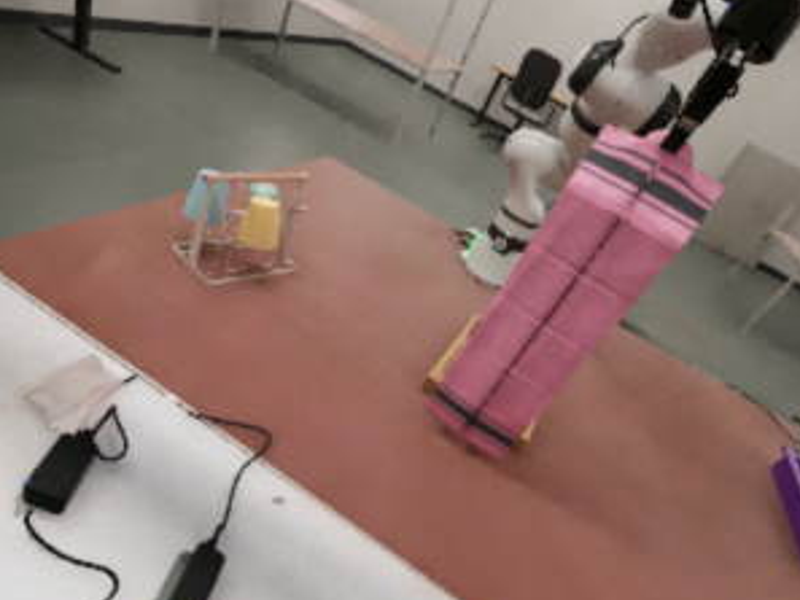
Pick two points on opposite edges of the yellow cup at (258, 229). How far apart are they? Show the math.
True size ≈ 9.7 cm
Opposite edges: (256, 249), (262, 197)
Apparent size = √((262 - 256)² + (249 - 197)²) = 52 px
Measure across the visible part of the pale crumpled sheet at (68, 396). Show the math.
True size ≈ 10.1 cm
Opposite edges: (46, 416), (102, 367)
Apparent size = √((102 - 46)² + (416 - 367)²) = 74 px
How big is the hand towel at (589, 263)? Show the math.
True size ≈ 51.3 cm
Opposite edges: (464, 441), (668, 152)
Apparent size = √((668 - 464)² + (441 - 152)²) = 354 px
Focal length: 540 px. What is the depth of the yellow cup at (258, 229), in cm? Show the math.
Depth = focal length × true size / apparent size = 540 × 9.7 / 52 = 100.7 cm
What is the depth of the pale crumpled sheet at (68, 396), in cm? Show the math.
Depth = focal length × true size / apparent size = 540 × 10.1 / 74 = 73.7 cm
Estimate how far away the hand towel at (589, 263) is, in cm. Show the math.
Depth = focal length × true size / apparent size = 540 × 51.3 / 354 = 78.3 cm
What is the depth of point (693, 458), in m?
1.200
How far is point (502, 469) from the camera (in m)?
0.924
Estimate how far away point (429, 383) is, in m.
0.988
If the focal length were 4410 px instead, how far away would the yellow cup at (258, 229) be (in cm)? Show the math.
Depth = focal length × true size / apparent size = 4410 × 9.7 / 52 = 822.6 cm
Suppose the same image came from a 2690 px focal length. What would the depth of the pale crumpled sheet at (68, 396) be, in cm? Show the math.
Depth = focal length × true size / apparent size = 2690 × 10.1 / 74 = 367.1 cm
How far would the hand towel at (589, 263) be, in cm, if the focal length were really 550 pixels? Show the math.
Depth = focal length × true size / apparent size = 550 × 51.3 / 354 = 79.7 cm
